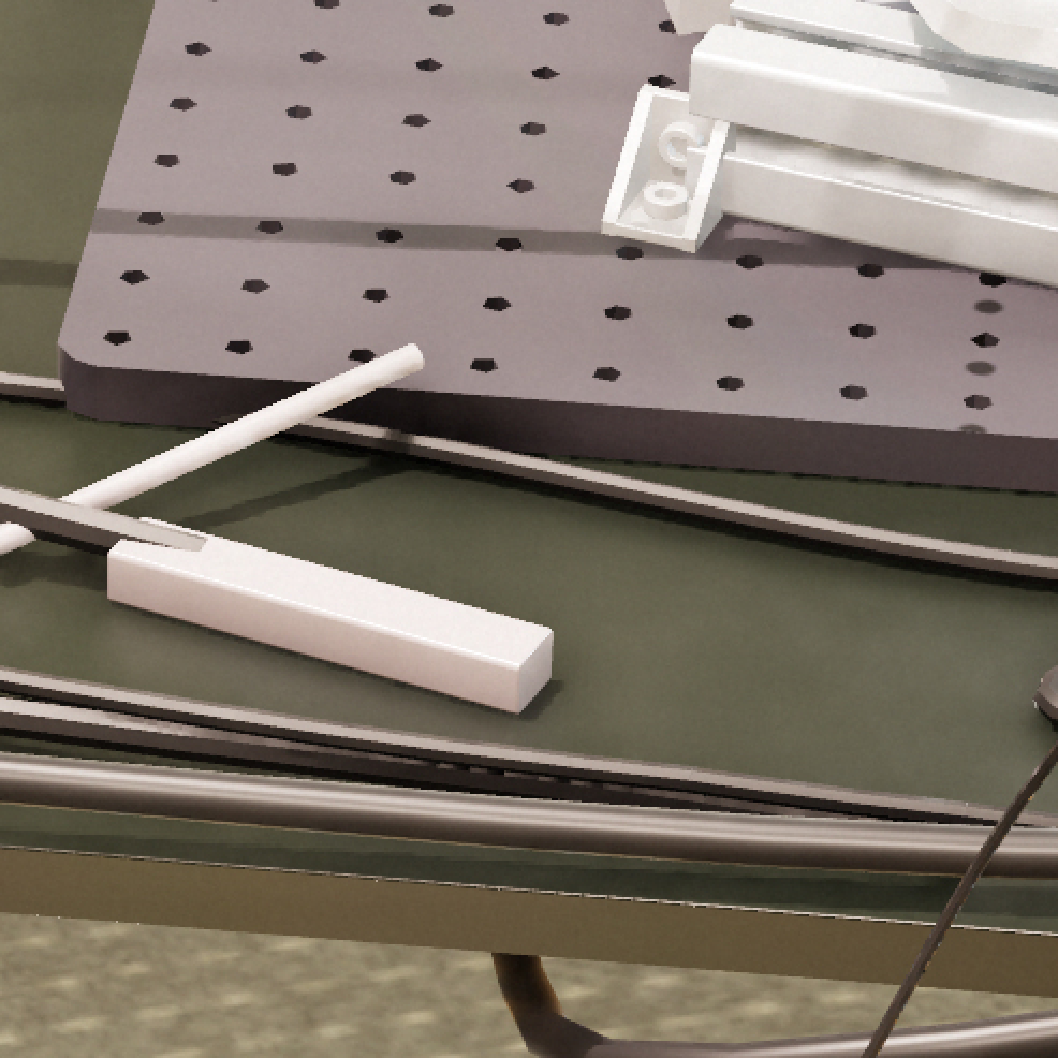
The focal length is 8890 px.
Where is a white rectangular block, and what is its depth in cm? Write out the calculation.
Pixel: (265, 604)
Edge pixels: (109, 553), (551, 676)
Apparent size = √((551 - 109)² + (676 - 553)²) = 459 px
Physical size ≈ 9.4 cm
Depth = focal length × physical size / apparent size = 8890 × 9.4 / 459 = 182.1 cm
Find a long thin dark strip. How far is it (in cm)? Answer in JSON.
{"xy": [159, 737], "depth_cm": 172.6}
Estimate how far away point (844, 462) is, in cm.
182.6
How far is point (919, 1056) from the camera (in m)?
1.683
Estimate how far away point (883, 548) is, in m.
1.799
